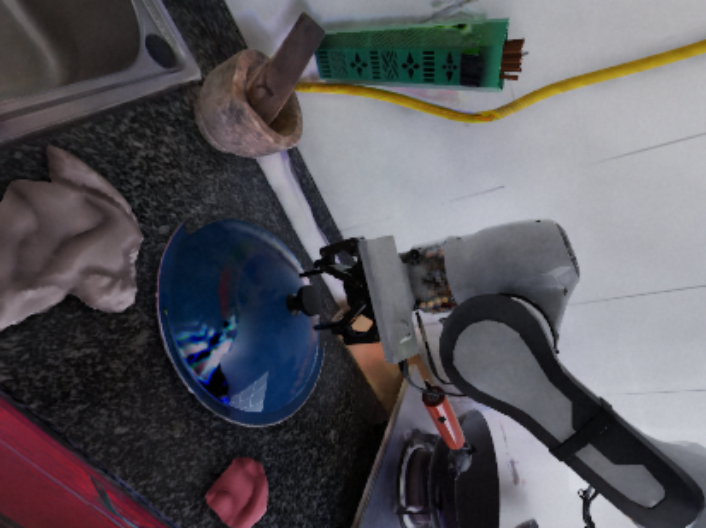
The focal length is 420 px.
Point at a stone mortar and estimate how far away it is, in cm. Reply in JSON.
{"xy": [224, 106], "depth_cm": 52.4}
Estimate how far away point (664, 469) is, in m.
0.332
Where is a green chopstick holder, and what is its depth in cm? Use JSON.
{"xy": [412, 55], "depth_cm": 52.8}
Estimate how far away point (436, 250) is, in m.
0.470
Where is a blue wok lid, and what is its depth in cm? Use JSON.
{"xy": [221, 282], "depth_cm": 53.1}
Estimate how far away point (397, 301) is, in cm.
44.4
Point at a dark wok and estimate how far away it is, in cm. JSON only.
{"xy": [467, 510], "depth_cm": 87.4}
